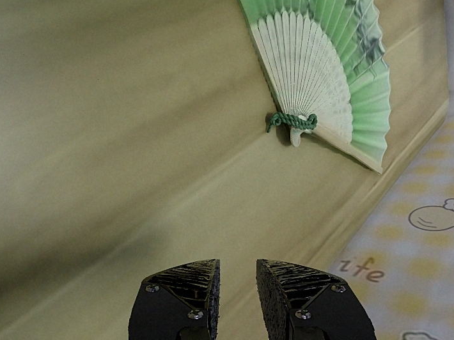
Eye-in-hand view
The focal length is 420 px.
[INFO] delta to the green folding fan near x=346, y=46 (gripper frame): Right 10.7cm, up 13.3cm, forward 19.6cm
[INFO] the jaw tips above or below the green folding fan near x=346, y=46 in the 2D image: Below
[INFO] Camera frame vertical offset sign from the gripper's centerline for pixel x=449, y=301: Down
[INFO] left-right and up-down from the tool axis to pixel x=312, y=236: Right 7.4cm, down 3.6cm
